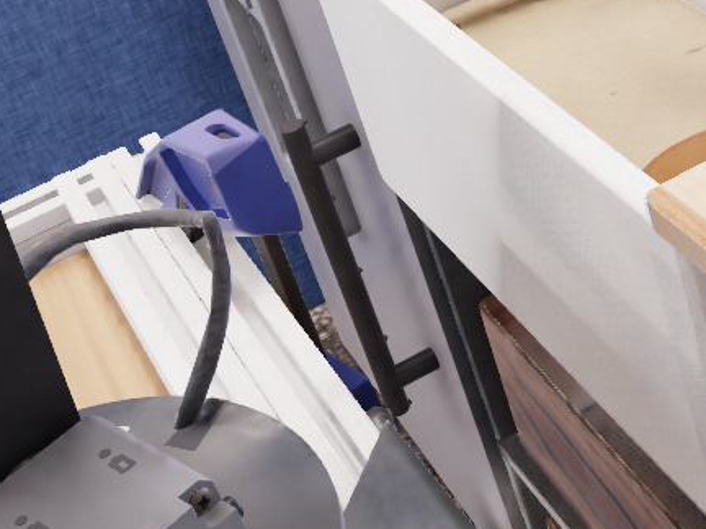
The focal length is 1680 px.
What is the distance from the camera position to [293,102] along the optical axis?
95.3cm

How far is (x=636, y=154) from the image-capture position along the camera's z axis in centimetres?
69.4

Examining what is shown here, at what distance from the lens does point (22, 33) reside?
1198 mm

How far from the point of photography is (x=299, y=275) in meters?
1.374

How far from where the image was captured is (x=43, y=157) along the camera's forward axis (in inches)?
49.08

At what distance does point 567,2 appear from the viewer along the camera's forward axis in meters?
0.827

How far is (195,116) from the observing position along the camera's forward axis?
1.276 m

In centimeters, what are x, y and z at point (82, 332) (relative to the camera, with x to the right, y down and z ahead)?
(-8.5, 2.1, 54.1)

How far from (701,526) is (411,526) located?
509mm

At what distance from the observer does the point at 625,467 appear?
757 mm

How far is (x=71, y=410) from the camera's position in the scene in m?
0.278

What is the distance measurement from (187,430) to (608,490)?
50.1 centimetres

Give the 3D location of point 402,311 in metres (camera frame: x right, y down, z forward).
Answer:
(0.030, 0.028, 1.007)

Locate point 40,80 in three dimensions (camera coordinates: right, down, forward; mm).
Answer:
(-223, -132, 1219)
